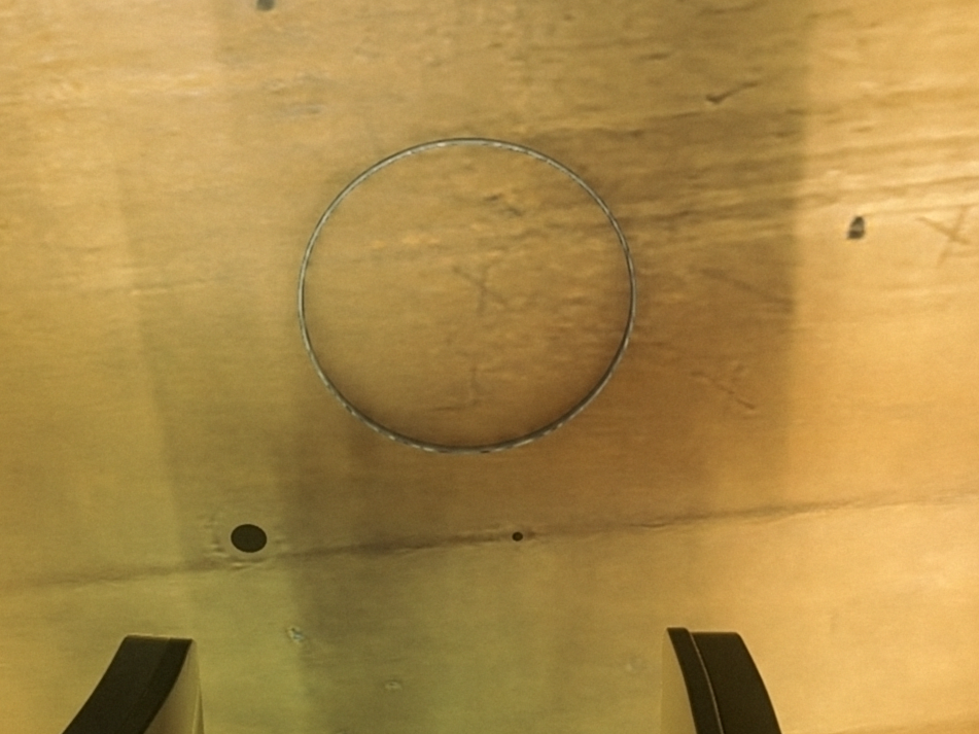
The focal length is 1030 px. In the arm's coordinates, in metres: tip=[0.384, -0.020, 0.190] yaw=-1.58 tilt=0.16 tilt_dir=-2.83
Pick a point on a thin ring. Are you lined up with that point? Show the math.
Thin ring: at (353, 183)
Going straight down, the gripper lands at: (428, 250)
Error right in the picture ≈ -0.016 m
Error up in the picture ≈ 0.017 m
Picture right, in the arm's axes = (cos(yaw), sin(yaw)) = (cos(-1.58), sin(-1.58)) = (-0.009, -1.000)
Picture up, in the arm's axes = (-sin(yaw), cos(yaw)) = (1.000, -0.009)
Move = error right × picture right + error up × picture up = -0.016 × (-0.009, -1.000) + 0.017 × (1.000, -0.009) = (0.017, 0.016) m
Target = tip + move = (0.384, -0.020) + (0.017, 0.016) = (0.401, -0.004) m
Length of the move = √(0.017² + 0.016²) = 0.023 m
Lined up (within 0.02 m)? 0.023 ≥ 0.02, so no
